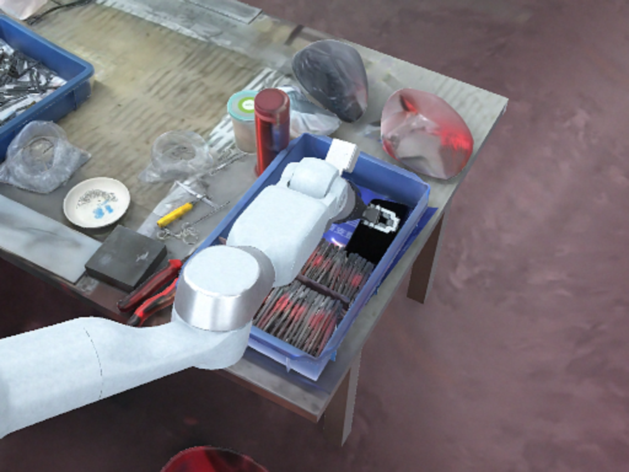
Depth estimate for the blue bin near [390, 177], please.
156cm
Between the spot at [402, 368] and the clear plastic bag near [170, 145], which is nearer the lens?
The clear plastic bag near [170, 145]
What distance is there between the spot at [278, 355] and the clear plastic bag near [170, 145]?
51cm
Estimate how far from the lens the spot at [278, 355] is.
136cm
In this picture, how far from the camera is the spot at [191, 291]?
91cm
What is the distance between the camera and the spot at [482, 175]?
250cm
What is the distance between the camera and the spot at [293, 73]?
181cm
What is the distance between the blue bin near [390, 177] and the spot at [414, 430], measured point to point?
73cm
